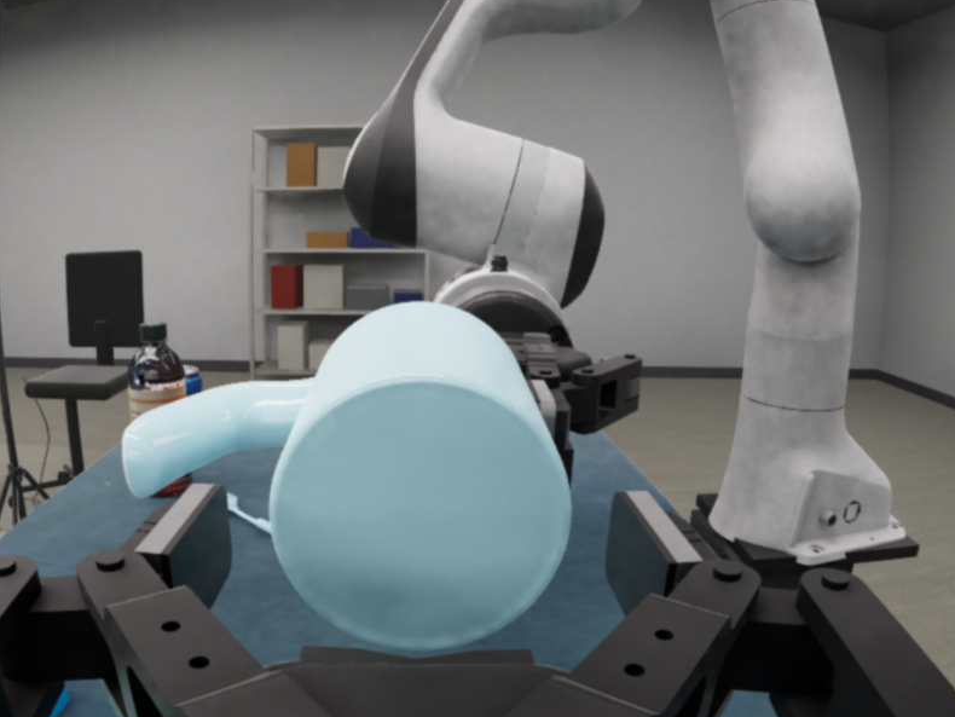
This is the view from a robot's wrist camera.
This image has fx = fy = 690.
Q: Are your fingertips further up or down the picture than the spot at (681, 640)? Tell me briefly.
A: In the picture, the fingertips appear further up.
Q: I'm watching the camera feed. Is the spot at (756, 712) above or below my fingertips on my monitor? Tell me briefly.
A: In the shot, the spot at (756, 712) is below the fingertips.
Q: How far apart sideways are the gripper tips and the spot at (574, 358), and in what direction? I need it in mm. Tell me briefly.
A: For the spot at (574, 358): 71 millimeters right.
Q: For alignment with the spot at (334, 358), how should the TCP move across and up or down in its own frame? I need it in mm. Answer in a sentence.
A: Go 25 millimeters left and 28 millimeters up.
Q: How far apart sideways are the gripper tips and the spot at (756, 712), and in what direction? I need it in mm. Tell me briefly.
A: For the spot at (756, 712): 218 millimeters right.
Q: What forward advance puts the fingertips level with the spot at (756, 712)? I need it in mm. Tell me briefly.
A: Close to 177 millimeters.
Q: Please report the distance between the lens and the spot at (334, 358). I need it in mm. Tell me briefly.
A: Maybe 199 millimeters.
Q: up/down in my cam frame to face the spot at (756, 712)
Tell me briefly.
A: Down from the camera's view.
